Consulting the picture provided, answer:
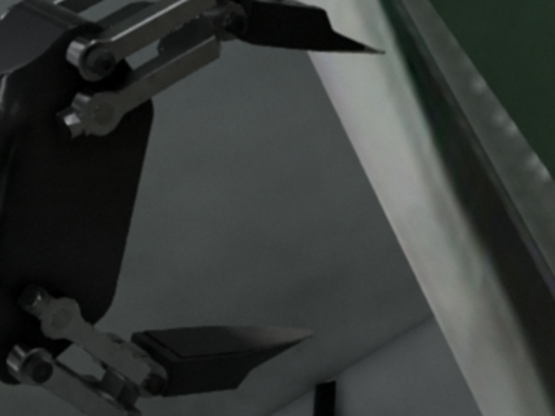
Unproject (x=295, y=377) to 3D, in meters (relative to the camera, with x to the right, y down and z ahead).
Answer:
(0.014, 0.136, 1.135)

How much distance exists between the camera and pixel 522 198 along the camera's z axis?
2.139 ft

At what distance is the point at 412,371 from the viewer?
112.3 centimetres

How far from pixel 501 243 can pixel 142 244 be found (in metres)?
0.522

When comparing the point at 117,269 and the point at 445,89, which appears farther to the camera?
the point at 445,89

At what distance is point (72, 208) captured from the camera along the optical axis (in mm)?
342

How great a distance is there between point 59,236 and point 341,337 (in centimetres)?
78.1

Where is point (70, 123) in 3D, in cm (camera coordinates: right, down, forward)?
(-4.8, -2.0, 32.7)

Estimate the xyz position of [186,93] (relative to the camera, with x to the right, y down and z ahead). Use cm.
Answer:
(-5.4, -6.7, 83.1)

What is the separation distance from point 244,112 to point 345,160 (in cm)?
10.0

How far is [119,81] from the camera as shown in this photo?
336 mm

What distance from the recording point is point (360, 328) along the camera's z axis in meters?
1.109

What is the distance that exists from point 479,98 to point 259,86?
0.142 m

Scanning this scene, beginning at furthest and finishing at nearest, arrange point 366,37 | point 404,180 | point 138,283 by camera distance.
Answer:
point 138,283
point 366,37
point 404,180

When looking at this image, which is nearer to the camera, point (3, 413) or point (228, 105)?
point (228, 105)

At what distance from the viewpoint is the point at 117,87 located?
333 mm

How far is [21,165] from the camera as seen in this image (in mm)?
328

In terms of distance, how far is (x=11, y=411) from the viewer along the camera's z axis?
103.6cm

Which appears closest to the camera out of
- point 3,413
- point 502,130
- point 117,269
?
point 117,269

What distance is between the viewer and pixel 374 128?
47.4 centimetres

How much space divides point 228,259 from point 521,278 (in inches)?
22.12

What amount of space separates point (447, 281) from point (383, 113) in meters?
0.068

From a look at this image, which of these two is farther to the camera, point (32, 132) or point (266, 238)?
point (266, 238)
